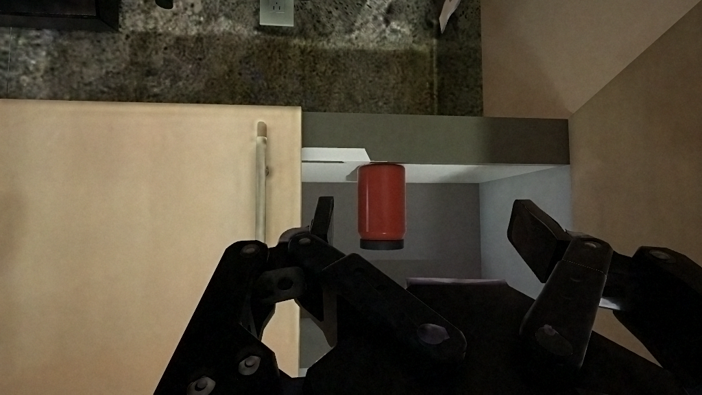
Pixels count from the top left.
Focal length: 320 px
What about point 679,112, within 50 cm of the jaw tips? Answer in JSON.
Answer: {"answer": true}
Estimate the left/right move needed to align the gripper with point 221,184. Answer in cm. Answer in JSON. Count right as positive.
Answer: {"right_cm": -20.5}
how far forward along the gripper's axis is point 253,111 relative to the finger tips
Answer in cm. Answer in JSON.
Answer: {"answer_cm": 25.9}
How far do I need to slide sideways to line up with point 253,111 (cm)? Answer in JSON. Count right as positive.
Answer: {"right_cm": -16.8}
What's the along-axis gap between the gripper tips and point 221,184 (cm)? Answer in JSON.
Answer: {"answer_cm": 21.0}
